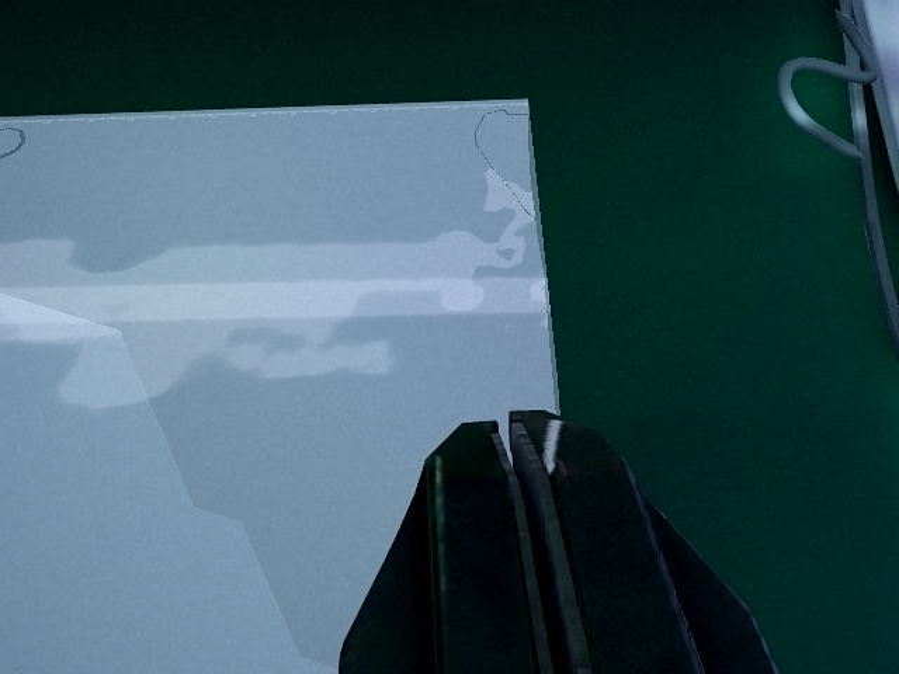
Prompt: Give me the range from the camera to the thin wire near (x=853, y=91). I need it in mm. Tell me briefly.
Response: I'd say 175 mm.

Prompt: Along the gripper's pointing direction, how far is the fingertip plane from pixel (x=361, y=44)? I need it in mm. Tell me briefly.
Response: 96 mm in the pointing direction.

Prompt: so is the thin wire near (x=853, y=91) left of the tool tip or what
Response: Nope.

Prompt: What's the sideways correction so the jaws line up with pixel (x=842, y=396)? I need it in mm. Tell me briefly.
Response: Probably 66 mm to the right.

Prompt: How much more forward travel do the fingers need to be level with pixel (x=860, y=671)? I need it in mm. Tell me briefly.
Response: 6 mm or so.

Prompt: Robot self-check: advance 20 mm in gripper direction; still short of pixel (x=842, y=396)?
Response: Yep.

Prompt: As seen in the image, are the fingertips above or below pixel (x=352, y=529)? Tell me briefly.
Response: In the image, the fingertips are above pixel (x=352, y=529).

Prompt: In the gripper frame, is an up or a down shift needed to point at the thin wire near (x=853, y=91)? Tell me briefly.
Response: It's up in the gripper's frame.

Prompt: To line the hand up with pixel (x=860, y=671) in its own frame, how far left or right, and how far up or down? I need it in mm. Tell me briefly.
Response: It's 61 mm to the right and 52 mm down.

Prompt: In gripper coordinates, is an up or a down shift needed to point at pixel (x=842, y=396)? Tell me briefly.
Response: Move down.

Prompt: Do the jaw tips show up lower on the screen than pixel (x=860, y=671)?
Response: Nope.

